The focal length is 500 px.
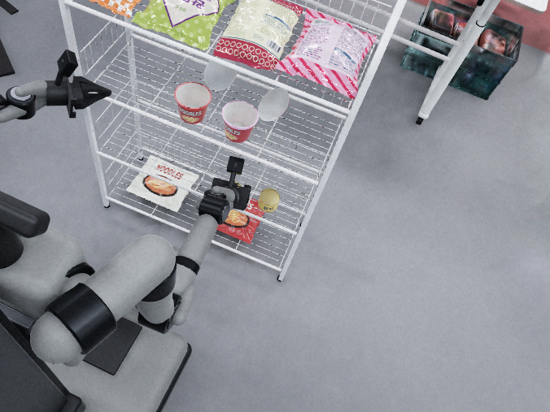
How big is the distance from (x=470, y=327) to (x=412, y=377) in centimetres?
31.1

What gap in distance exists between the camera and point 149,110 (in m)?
2.068

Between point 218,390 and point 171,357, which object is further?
point 218,390

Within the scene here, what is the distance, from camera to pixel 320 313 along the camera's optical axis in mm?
1719

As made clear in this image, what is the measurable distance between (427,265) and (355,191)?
40.2 centimetres

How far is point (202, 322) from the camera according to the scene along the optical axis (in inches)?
64.12

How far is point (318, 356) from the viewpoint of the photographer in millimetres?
1636

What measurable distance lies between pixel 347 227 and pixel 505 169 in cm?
85.0

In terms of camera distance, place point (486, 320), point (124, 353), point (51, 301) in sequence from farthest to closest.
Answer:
point (486, 320)
point (124, 353)
point (51, 301)

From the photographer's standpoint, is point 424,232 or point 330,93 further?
point 330,93

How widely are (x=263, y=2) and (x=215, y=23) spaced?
0.403 feet

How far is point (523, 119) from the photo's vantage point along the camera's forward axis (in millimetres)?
2442

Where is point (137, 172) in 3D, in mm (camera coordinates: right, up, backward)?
(-526, 128, -1896)

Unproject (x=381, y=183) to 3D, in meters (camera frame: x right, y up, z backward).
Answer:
(0.440, 0.094, -2.075)

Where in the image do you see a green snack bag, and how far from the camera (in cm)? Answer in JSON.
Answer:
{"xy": [184, 14], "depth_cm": 107.5}

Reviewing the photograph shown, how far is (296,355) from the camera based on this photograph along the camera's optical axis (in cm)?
162.5

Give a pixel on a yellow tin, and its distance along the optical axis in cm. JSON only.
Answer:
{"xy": [268, 203], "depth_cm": 149.0}

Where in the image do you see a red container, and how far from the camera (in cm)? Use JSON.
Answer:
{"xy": [194, 97], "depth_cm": 131.7}

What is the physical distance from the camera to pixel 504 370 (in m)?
1.724

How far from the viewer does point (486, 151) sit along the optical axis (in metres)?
2.281

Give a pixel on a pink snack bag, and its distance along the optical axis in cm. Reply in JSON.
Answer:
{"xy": [333, 59], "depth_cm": 103.7}

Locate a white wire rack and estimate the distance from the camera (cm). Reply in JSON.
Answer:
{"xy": [328, 169], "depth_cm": 120.5}
